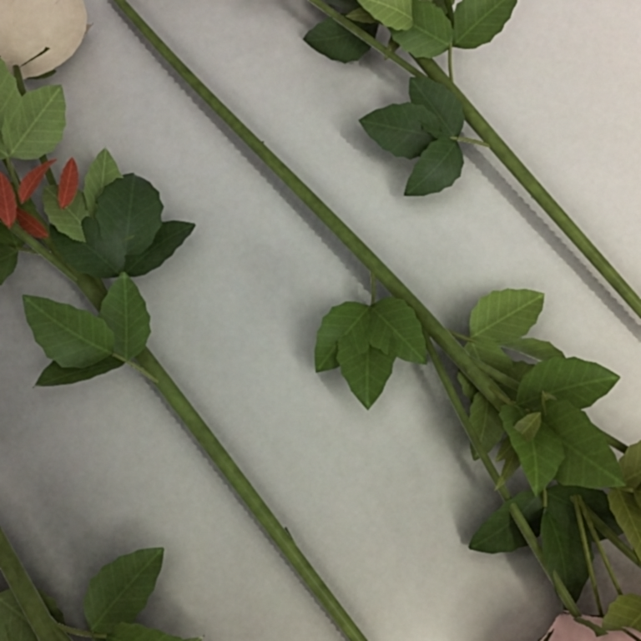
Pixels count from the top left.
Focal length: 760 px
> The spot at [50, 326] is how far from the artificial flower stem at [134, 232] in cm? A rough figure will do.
About 6cm.
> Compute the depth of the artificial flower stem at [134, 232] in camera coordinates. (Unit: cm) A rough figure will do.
About 31cm.
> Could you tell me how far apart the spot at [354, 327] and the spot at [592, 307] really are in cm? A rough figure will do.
About 11cm.
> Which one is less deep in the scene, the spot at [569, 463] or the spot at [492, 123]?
The spot at [569, 463].
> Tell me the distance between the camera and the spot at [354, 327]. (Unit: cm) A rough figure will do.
About 30cm.
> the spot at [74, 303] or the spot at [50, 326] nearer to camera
The spot at [50, 326].
